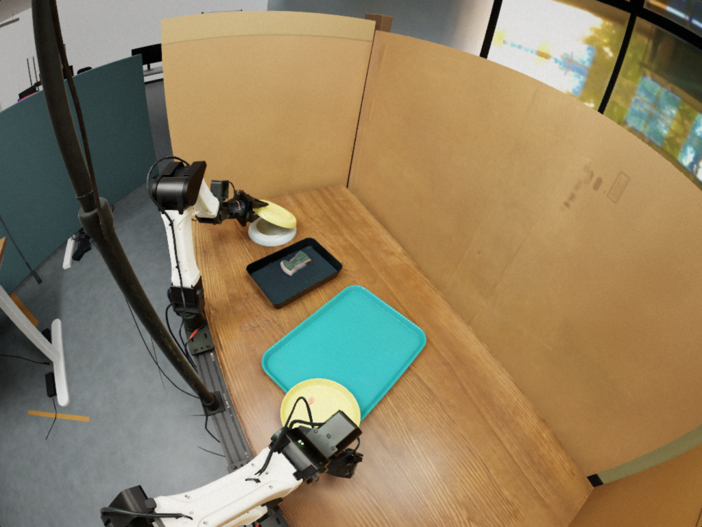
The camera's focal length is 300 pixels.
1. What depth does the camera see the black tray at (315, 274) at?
Roughly 96.8 cm.
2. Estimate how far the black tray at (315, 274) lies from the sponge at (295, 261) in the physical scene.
Roughly 8.1 cm.
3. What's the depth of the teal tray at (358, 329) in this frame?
Roughly 85.5 cm.
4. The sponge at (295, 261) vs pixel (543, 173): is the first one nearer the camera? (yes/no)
No.
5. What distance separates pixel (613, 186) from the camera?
Roughly 43.2 cm.
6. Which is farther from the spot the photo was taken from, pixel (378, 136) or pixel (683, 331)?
Pixel (378, 136).
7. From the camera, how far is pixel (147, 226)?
Roughly 206.0 cm.
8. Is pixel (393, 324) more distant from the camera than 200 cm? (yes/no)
No.
